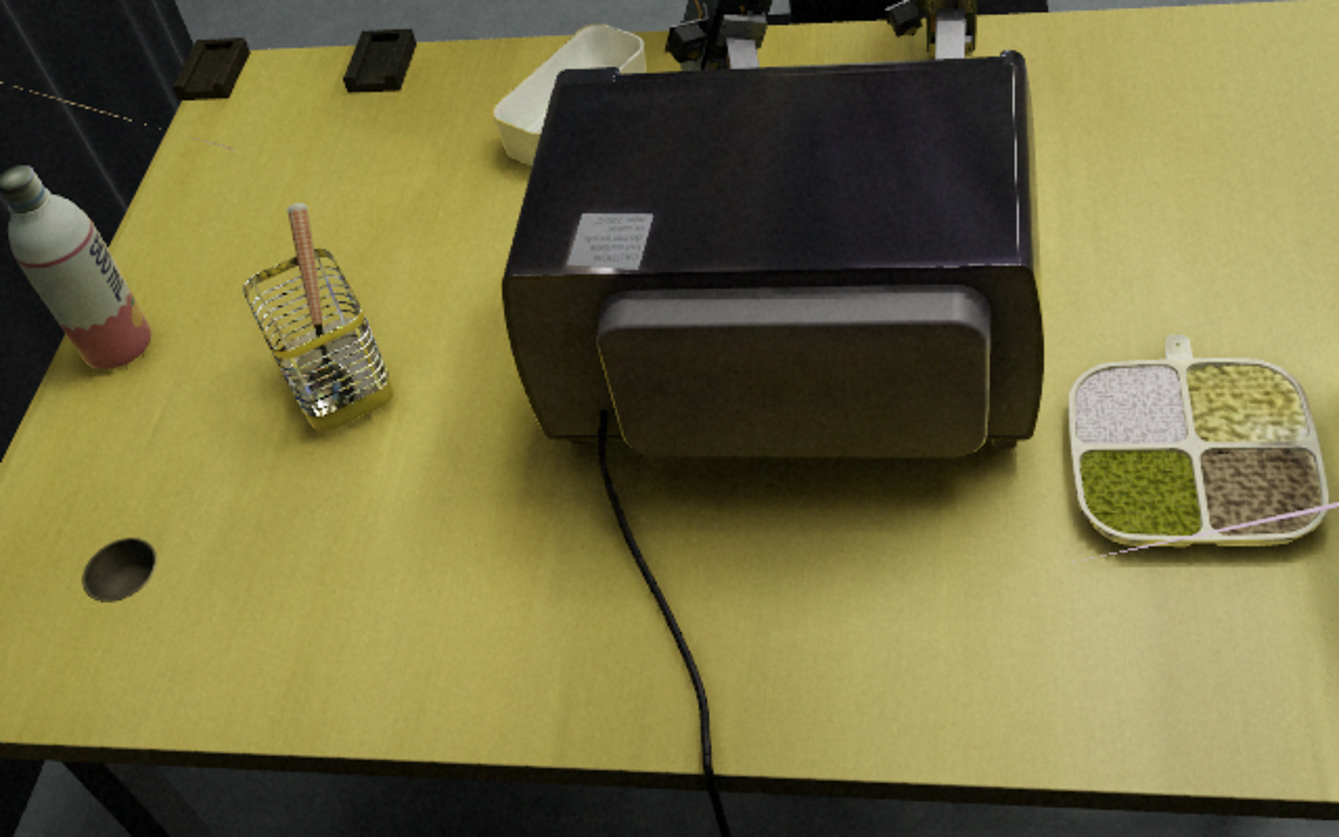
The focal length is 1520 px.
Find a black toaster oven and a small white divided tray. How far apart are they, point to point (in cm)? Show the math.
Black toaster oven: pixel (647, 222), depth ≈ 102.5 cm
Small white divided tray: pixel (1174, 363), depth ≈ 112.0 cm
Offset in the image plane ≈ 39.8 cm
Depth offset = 112.0 - 102.5 = 9.5 cm
Total distance = sqrt(offset in the image plane^2 + depth offset^2) = sqrt(39.8^2 + 9.5^2) = 40.9 cm
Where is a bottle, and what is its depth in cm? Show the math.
Pixel: (91, 277)
Edges: (42, 300), (112, 258)
Apparent span = sqrt((112 - 42)^2 + (300 - 258)^2) = 82 px
Real span ≈ 6.6 cm
Depth = focal length * real span / apparent span = 1520 * 6.6 / 82 = 122.3 cm
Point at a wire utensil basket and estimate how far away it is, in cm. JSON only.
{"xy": [375, 383], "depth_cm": 120.7}
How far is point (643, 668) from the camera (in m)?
1.041
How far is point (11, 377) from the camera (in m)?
1.920
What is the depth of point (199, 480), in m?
1.210
